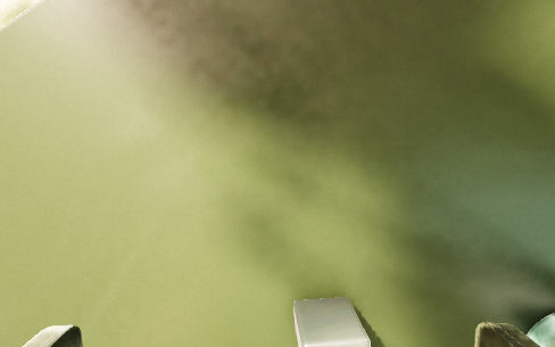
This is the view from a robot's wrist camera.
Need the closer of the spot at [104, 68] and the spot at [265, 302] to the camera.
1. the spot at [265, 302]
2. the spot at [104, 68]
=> 2.
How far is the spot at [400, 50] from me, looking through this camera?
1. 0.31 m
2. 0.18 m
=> 2.
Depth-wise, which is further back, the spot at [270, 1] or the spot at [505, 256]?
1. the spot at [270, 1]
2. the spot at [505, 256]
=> 2.
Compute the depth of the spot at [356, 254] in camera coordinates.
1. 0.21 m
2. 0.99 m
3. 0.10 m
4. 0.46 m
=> 1.
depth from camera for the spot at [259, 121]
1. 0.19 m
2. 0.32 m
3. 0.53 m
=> 1.
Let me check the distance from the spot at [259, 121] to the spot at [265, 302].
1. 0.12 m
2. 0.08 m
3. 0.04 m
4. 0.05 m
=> 1.
